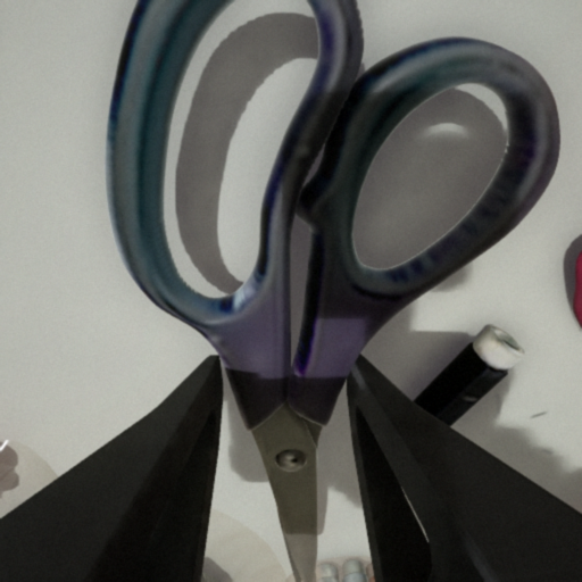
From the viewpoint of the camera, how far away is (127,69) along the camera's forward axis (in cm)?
6.8

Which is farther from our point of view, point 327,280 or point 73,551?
point 327,280

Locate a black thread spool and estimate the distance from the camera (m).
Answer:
(488, 366), 0.133 m

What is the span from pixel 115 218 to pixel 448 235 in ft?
0.238

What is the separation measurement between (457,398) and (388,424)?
75 mm

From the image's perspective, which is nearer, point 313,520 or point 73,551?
point 73,551

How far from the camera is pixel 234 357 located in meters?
0.102

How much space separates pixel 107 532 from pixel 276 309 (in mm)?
55

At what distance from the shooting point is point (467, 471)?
0.198ft

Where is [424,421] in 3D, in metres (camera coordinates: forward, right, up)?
(0.075, 0.025, -0.024)

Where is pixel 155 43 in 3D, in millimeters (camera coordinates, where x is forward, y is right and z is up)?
(66, -22, 40)

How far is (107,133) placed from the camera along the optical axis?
75 mm

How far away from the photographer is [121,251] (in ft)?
0.282

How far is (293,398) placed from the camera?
0.365 ft

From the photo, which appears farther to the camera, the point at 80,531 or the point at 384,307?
the point at 384,307

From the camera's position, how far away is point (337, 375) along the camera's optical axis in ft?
0.348

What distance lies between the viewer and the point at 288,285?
94mm

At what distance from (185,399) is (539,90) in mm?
89
